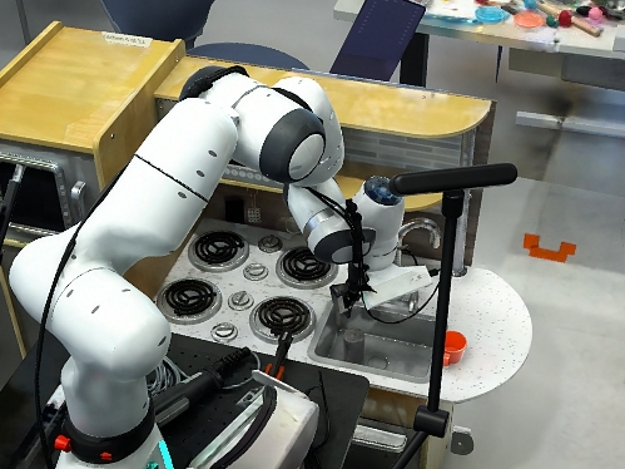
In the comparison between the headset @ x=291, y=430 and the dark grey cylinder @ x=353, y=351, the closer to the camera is the headset.
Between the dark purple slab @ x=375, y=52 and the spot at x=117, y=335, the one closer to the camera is the spot at x=117, y=335.
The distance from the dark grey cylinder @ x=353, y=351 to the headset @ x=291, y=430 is 0.6 metres.
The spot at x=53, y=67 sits 1.9 metres from the camera.
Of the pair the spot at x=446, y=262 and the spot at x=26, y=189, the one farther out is the spot at x=26, y=189.
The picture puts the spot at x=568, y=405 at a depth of 2.5 metres.
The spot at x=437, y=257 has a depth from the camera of 2.1 metres.
